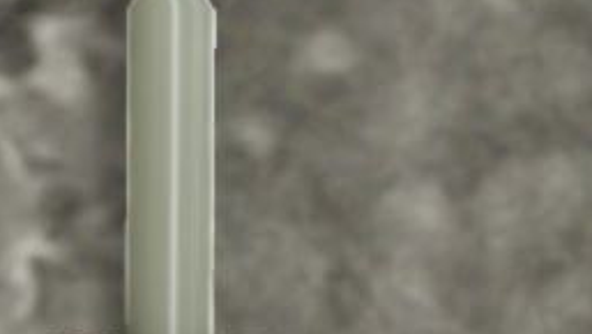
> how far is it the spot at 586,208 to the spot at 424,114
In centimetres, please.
Looks like 2.8 cm.
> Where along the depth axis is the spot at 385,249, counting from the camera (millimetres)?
Looks like 254 mm.
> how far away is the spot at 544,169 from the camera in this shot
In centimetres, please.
I'd estimate 25.8 cm.
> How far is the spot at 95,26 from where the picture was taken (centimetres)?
It's about 24.7 cm away.
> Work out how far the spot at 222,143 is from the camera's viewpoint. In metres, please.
0.250 m from the camera.
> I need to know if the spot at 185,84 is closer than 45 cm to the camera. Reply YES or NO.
YES
